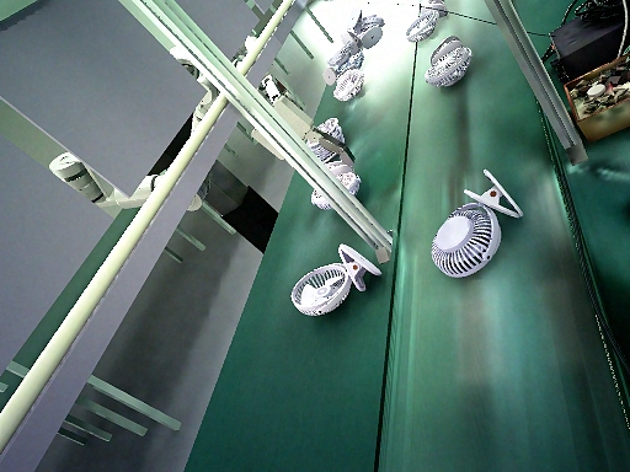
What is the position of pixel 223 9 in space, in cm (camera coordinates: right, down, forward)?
(-18.3, -45.2, 88.2)

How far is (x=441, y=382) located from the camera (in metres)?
0.724

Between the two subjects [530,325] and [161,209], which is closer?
[161,209]

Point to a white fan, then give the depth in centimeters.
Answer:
(464, 230), 81.5 centimeters

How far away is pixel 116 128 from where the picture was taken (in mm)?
592

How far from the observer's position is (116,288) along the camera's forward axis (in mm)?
521

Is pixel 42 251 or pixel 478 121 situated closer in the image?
pixel 42 251

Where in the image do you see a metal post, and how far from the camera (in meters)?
(517,38), 0.716 meters

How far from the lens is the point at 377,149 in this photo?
4.585 feet

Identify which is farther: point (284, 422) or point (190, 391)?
point (190, 391)

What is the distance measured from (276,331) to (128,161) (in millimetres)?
650

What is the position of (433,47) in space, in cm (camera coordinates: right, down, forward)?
(44.2, -70.4, 165.0)

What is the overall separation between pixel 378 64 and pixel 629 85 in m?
1.244

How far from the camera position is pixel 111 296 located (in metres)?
0.513

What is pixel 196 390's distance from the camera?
2707 millimetres

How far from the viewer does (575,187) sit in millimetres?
792

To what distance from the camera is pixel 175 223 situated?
24.34 inches

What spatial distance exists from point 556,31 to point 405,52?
2.764ft

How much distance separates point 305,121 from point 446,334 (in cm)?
74.4
